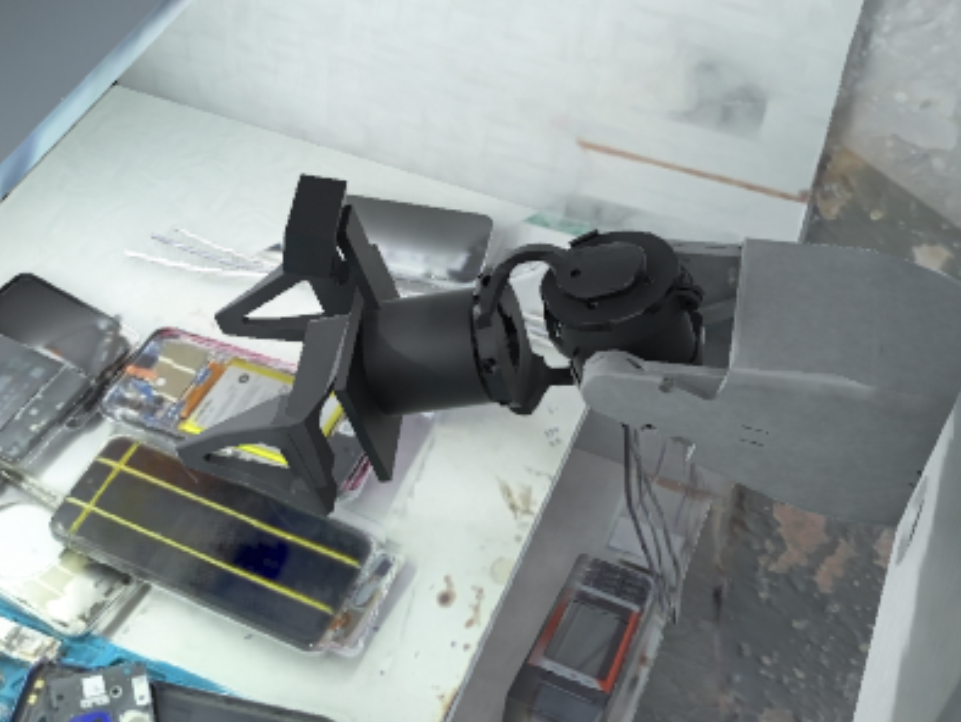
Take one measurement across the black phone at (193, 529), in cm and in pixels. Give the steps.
Real span ≈ 17.4 cm
Edges: (78, 479), (351, 599)
Apparent span = √((351 - 78)² + (599 - 479)²) = 298 px
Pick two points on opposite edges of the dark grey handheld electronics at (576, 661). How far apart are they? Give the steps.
Real span ≈ 6.6 cm
Edges: (533, 643), (623, 681)
Apparent span = √((623 - 533)² + (681 - 643)²) = 98 px
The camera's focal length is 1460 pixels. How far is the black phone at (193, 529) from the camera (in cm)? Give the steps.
Distance = focal length · real span / apparent span = 1460 · 17.4 / 298 = 85.2 cm
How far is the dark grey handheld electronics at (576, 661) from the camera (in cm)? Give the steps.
Distance = focal length · real span / apparent span = 1460 · 6.6 / 98 = 98.3 cm
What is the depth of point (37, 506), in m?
0.869
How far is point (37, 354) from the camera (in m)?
0.920
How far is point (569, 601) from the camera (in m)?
1.051
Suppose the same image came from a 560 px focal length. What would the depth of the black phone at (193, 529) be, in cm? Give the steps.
Distance = focal length · real span / apparent span = 560 · 17.4 / 298 = 32.7 cm
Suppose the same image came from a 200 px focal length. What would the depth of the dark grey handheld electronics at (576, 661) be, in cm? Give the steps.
Distance = focal length · real span / apparent span = 200 · 6.6 / 98 = 13.5 cm
